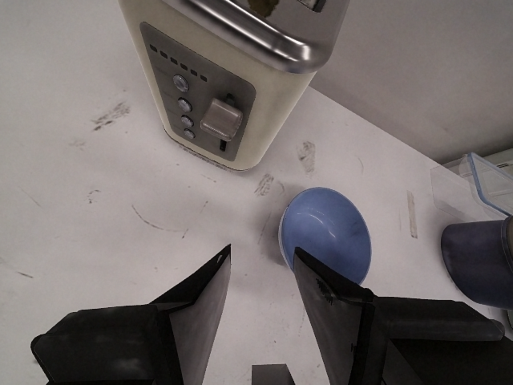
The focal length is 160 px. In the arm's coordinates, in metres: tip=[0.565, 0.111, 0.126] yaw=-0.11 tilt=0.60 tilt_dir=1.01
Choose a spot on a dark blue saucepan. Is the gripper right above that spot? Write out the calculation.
Dark blue saucepan: pixel (481, 250)
Where the gripper would land: (237, 248)
Offset right in the image ≈ 0.430 m
Offset up in the image ≈ -0.020 m
Image right, in the arm's axes = (cos(yaw), sin(yaw)) = (cos(-0.11), sin(-0.11)) = (0.994, -0.110)
Image up, in the arm's axes = (-sin(yaw), cos(yaw)) = (0.110, 0.994)
Move = offset right · image right + offset up · image up = 0.430 · (0.994, -0.110) + (-0.020) · (0.110, 0.994) = (0.425, -0.067) m
Target = tip + move = (0.565, 0.111) + (0.425, -0.067) = (0.990, 0.044) m
Length of the move = √(0.425² + (-0.067)²) = 0.430 m
Lined up (within 0.02 m)? 0.430 ≥ 0.02, so no
